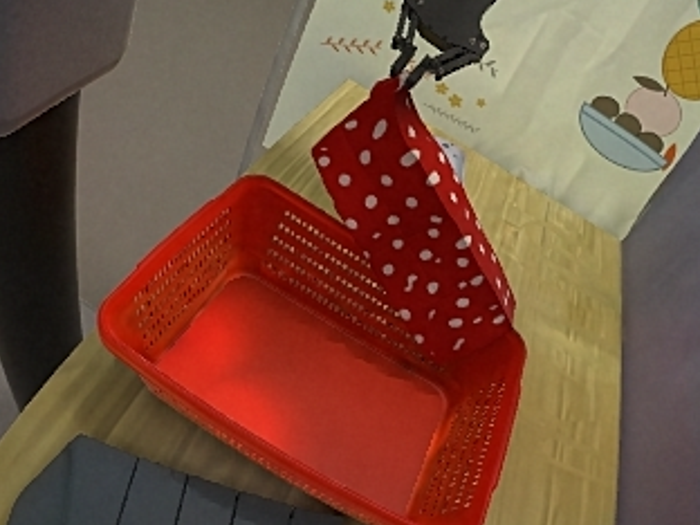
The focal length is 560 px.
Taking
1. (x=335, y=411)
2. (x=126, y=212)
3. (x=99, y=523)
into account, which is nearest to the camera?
(x=99, y=523)

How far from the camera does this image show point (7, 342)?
0.588 m

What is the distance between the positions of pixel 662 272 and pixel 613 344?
0.137 metres

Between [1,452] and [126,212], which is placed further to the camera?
[126,212]

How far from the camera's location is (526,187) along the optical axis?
96.8 centimetres

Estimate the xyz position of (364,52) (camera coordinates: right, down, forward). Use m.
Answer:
(0.017, -0.383, 0.981)

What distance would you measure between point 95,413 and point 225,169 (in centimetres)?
142.9

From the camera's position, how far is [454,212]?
510mm

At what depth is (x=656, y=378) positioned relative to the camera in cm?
63.9

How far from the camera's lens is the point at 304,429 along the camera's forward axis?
52.9 centimetres

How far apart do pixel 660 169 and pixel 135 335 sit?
0.861 m

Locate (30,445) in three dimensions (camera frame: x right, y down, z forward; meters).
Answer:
(-0.287, 0.159, 0.424)

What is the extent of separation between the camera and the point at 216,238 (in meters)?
0.559

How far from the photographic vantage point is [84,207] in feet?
4.948

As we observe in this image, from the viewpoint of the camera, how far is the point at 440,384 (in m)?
0.613

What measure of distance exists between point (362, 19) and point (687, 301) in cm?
72.2

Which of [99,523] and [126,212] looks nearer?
[99,523]
